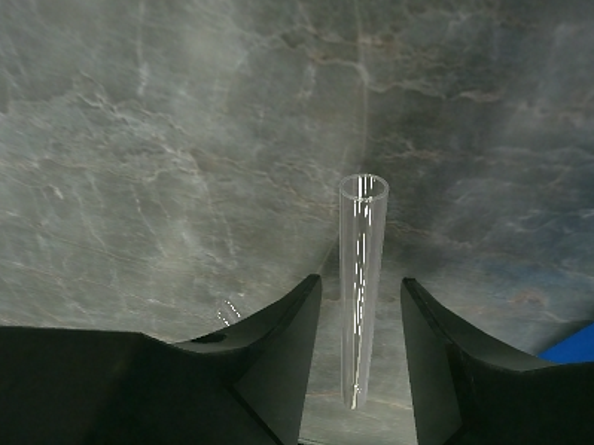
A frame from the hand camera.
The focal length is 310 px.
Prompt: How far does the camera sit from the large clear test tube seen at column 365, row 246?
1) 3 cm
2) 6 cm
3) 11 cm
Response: 3)

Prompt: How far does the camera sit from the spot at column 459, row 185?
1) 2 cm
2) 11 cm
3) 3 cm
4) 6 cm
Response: 2)

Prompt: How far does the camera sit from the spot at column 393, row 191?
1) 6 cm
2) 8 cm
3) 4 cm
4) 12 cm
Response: 4)

